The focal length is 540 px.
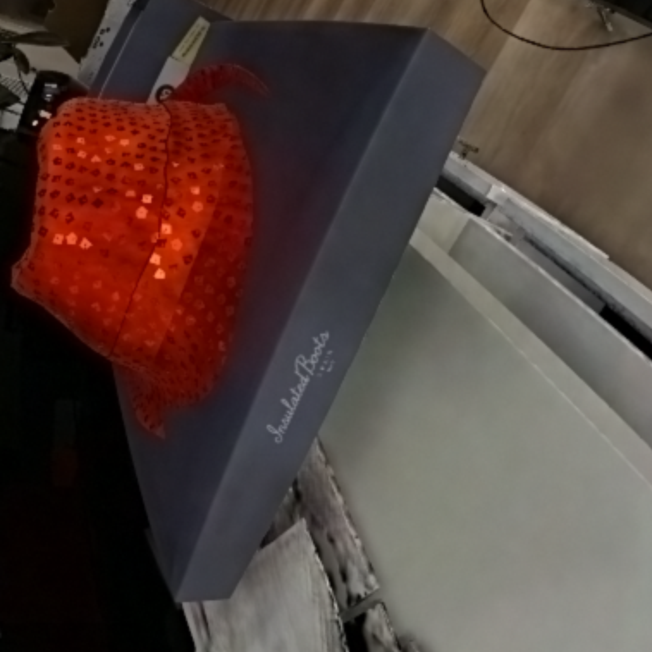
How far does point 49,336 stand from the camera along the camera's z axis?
46.5 centimetres

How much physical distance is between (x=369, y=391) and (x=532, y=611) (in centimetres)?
12.5

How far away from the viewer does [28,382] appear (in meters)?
0.403

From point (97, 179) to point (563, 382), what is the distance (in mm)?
210

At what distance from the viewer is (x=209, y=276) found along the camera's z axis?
0.762 feet

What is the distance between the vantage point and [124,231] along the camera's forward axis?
22.4 cm

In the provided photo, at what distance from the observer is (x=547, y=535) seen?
161mm

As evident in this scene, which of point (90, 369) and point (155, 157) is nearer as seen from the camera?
point (155, 157)

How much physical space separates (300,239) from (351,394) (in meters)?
0.096

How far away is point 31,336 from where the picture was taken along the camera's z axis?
452mm

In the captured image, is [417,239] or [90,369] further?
[90,369]

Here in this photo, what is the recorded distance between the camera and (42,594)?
0.865 feet

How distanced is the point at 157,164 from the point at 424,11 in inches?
53.44

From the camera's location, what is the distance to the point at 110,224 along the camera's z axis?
0.728ft

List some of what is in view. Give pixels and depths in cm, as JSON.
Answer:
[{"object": "red hat", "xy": [140, 210], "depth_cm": 22.4}, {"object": "dark blue-grey box lid", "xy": [327, 117], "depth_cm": 19.5}]

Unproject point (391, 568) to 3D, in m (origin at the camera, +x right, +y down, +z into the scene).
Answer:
(0.027, 0.105, 0.218)

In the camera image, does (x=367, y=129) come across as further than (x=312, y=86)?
No

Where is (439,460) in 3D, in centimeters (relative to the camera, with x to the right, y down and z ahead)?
(4.5, 5.3, 20.8)
